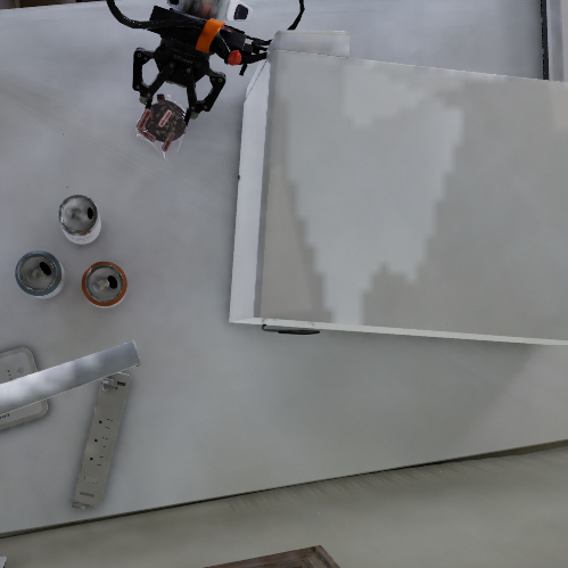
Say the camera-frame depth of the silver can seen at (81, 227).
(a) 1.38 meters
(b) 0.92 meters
(a)
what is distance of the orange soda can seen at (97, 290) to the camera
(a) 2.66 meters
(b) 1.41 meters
(b)
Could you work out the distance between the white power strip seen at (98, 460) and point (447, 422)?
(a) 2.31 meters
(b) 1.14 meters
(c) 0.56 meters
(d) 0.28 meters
(c)
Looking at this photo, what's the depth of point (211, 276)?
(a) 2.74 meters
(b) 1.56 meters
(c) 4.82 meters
(b)
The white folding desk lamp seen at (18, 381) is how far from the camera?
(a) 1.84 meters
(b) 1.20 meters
(b)
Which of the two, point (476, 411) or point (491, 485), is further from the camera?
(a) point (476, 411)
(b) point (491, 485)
(a)
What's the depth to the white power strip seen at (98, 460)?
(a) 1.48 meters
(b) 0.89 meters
(a)
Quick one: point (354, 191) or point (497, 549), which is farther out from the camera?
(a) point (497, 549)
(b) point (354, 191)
(b)
